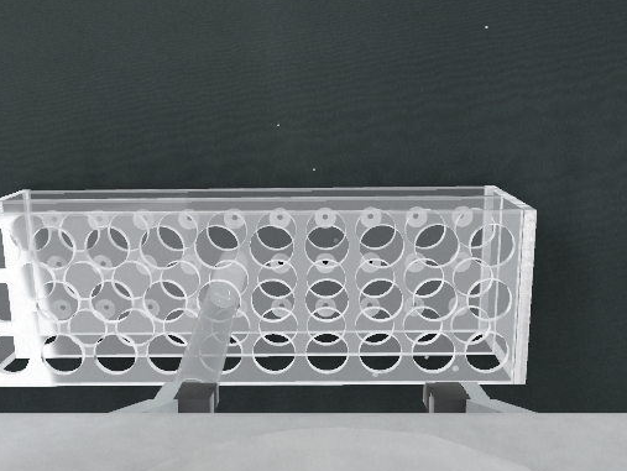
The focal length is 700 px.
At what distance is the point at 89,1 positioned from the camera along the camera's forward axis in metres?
0.352

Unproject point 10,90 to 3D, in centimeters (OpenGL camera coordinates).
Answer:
(-15.7, 7.5, -36.2)

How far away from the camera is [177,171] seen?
37.1 cm

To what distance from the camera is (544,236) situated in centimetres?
37.8

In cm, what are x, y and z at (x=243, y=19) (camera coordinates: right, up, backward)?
(-3.6, 10.9, -35.4)

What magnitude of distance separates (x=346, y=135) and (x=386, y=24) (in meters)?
0.059

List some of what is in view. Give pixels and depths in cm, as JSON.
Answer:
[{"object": "clear test tube rack", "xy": [135, 235], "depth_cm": 30.4}]

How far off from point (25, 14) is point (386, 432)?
0.348m

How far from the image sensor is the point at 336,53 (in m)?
0.357

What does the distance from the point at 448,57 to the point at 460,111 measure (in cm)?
2.8

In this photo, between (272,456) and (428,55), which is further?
(428,55)

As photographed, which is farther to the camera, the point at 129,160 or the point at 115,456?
the point at 129,160

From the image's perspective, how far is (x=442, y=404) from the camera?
179 mm

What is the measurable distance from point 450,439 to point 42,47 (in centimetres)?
31.0

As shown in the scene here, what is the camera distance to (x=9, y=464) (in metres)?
0.121

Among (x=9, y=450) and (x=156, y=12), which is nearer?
(x=9, y=450)

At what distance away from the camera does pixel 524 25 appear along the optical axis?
1.162 ft

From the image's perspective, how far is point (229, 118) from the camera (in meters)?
0.365
